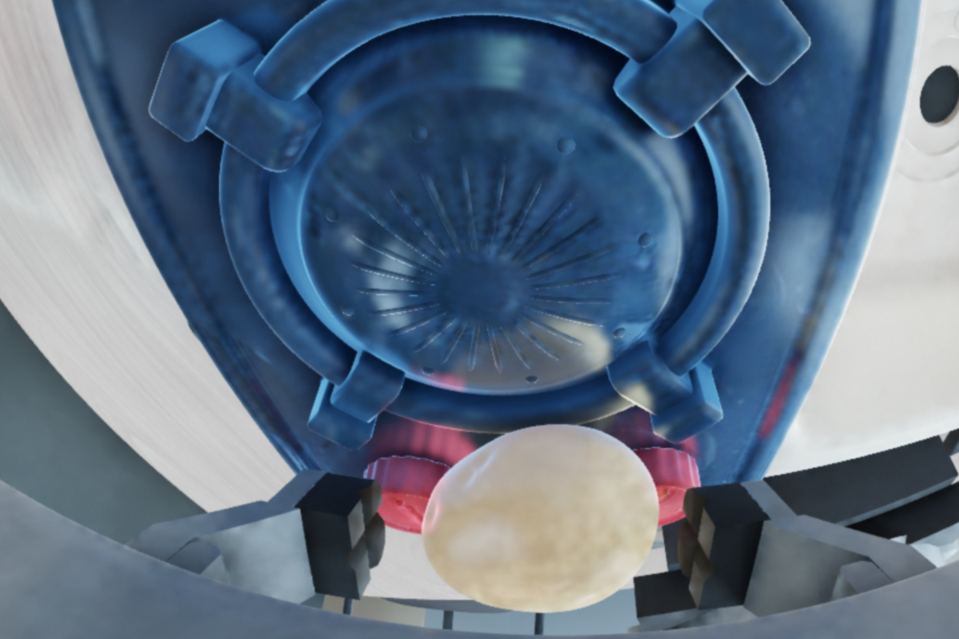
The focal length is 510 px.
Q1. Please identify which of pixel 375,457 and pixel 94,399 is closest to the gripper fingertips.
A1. pixel 375,457

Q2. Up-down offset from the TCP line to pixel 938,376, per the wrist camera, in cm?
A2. 1.0 up

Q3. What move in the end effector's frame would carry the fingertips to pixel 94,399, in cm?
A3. 37.1 left, 8.0 down, 20.8 forward

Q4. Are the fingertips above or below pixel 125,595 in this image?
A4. above

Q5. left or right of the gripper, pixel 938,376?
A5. right

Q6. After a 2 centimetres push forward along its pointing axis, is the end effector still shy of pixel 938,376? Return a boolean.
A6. true

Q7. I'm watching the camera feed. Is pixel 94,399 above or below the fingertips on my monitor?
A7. above

